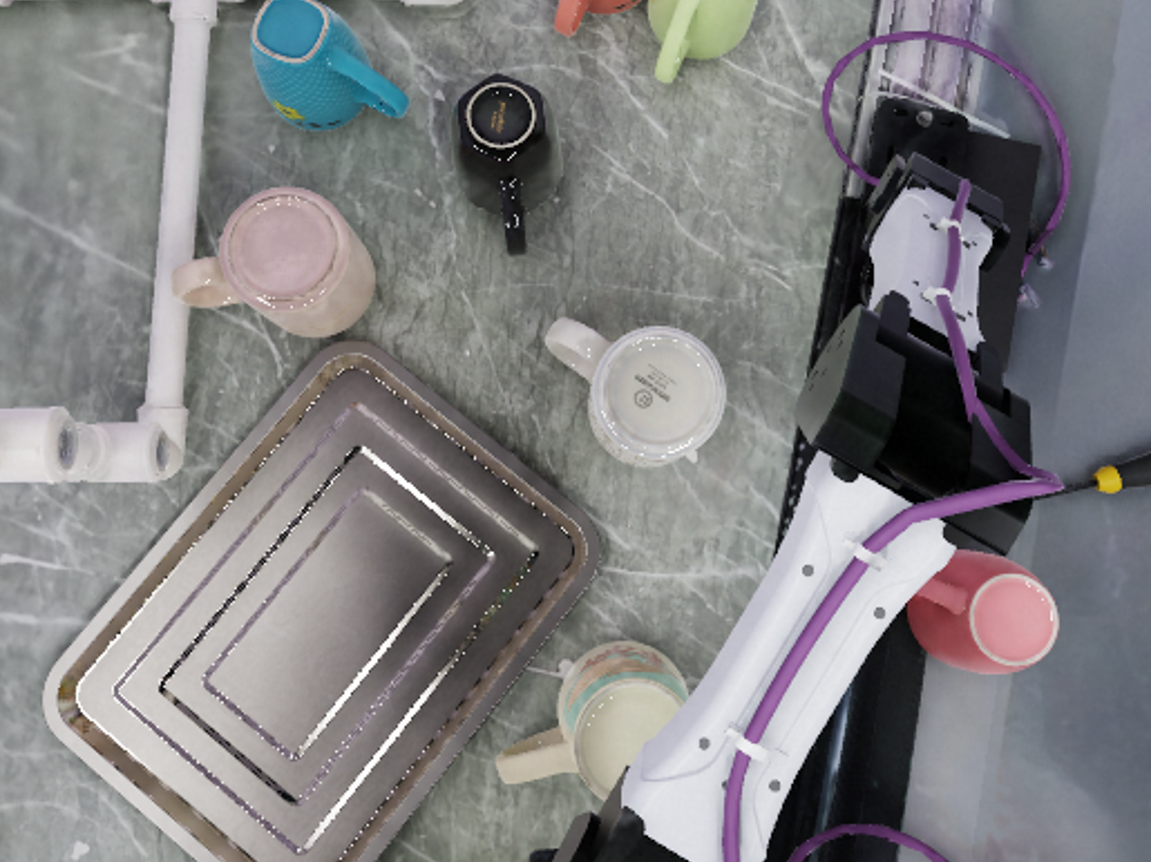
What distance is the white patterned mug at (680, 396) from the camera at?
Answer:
I'd estimate 79.1cm.
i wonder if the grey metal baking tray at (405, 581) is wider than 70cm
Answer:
no
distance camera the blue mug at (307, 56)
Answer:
Roughly 83.6cm from the viewpoint.
